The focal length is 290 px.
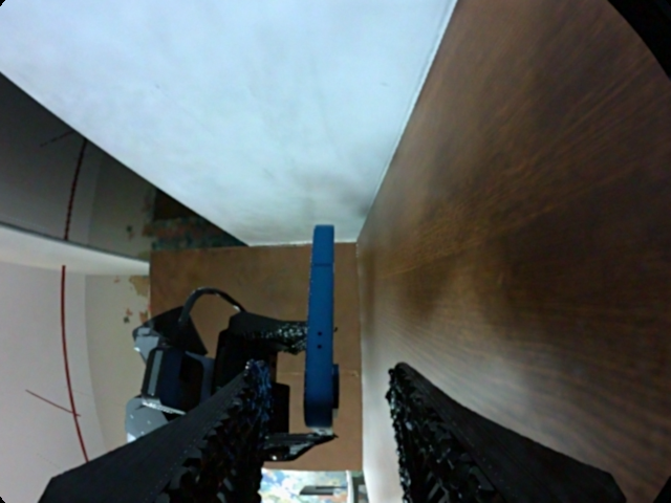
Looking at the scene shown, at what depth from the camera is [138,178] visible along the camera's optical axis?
457mm

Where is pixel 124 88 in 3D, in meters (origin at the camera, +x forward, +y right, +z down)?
(0.171, -0.182, -0.141)

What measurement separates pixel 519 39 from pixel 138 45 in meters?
0.23

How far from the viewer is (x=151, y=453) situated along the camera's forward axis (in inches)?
1.34

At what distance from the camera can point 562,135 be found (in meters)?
0.07

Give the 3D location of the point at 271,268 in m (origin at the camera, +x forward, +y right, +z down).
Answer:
(0.898, -0.206, 0.055)

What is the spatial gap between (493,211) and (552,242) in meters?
0.05

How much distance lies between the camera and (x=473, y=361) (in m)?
0.15

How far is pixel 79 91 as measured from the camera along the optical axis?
0.15 meters

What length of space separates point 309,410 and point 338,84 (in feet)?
0.77

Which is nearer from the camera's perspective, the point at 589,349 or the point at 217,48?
the point at 589,349

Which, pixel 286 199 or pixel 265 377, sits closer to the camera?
pixel 265 377

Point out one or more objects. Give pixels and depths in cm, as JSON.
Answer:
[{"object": "phone", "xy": [326, 378], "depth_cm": 7.2}]

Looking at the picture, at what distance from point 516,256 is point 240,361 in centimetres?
20.6

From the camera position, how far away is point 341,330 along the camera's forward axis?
0.86 meters

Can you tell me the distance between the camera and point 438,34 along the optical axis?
151mm

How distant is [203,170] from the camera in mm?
357

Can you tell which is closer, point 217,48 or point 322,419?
point 322,419
